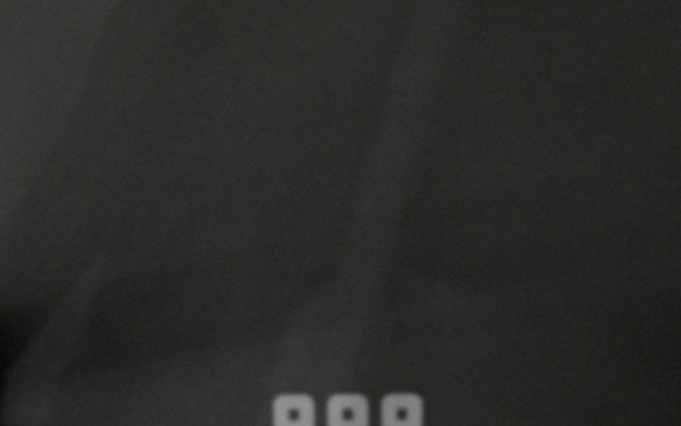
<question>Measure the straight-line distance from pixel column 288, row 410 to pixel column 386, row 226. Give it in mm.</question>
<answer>~25 millimetres</answer>
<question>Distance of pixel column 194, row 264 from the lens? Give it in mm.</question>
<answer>~115 millimetres</answer>
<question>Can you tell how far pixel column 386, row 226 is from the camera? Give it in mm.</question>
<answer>~114 millimetres</answer>
